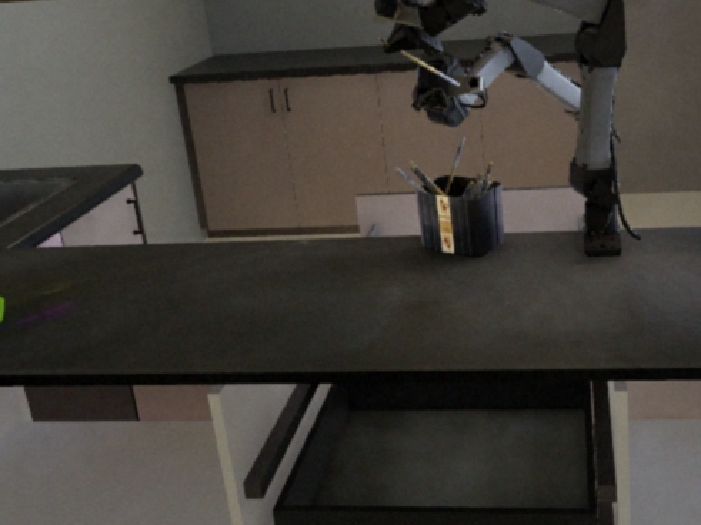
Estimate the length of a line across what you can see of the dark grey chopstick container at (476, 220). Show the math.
Real size ≈ 16.3 cm
Edge pixels: (419, 218), (502, 215)
Size in pixels = √((502 - 419)² + (218 - 215)²) = 83 px
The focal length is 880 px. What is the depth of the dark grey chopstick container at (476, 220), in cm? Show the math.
Depth = focal length · real size / size in pixels = 880 · 16.3 / 83 = 172.8 cm
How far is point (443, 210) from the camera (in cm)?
169.9
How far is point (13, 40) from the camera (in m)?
2.938
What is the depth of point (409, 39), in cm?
156.1
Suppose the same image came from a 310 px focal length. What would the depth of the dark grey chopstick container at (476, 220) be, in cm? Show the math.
Depth = focal length · real size / size in pixels = 310 · 16.3 / 83 = 60.9 cm
